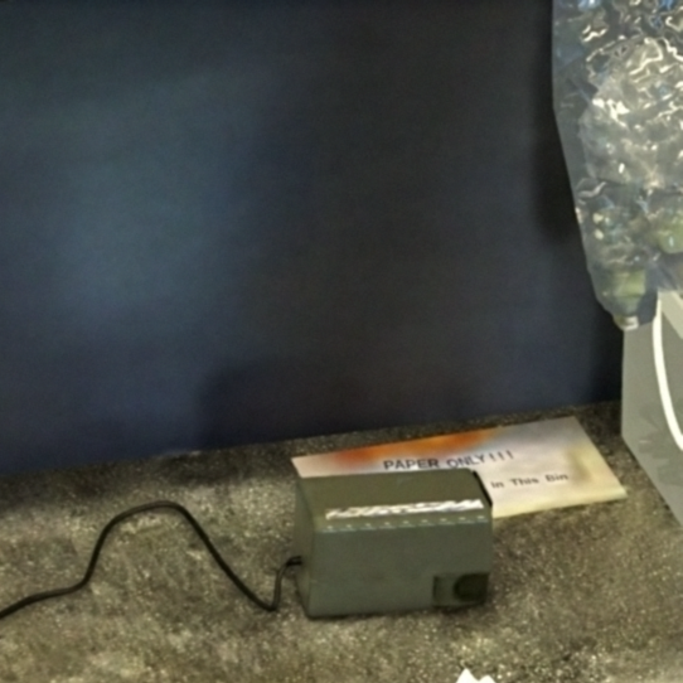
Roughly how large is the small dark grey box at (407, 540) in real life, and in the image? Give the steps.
Real size ≈ 17.3 cm
Endpoints: (291, 548), (492, 535)
Size in the image = √((492 − 291)² + (548 − 535)²) = 201 px
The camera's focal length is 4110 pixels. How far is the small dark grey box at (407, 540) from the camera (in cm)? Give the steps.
Depth = focal length × real size / size in the image = 4110 × 17.3 / 201 = 353.7 cm
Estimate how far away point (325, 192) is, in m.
3.53
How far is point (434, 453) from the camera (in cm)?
366.8
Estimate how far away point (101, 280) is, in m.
3.53
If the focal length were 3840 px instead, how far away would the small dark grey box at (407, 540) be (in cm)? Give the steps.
Depth = focal length × real size / size in the image = 3840 × 17.3 / 201 = 330.5 cm
